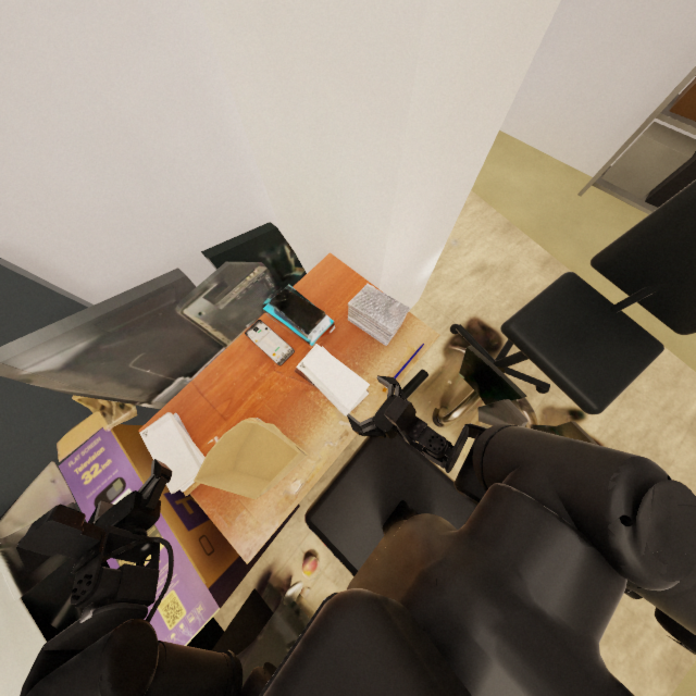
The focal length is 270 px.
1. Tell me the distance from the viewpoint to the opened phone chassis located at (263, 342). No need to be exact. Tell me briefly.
Looks like 32 inches.
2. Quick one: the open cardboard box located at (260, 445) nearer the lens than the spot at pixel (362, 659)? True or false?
False.
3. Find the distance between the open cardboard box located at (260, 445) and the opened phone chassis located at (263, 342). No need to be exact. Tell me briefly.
12 inches
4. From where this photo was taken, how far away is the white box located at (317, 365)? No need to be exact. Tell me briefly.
I'd estimate 28 inches.
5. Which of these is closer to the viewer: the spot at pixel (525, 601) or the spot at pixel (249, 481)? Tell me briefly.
It looks like the spot at pixel (525, 601) is nearer.
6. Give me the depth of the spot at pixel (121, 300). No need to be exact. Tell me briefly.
About 20 inches from the camera.
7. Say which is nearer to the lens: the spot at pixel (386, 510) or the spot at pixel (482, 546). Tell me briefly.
The spot at pixel (482, 546) is closer.
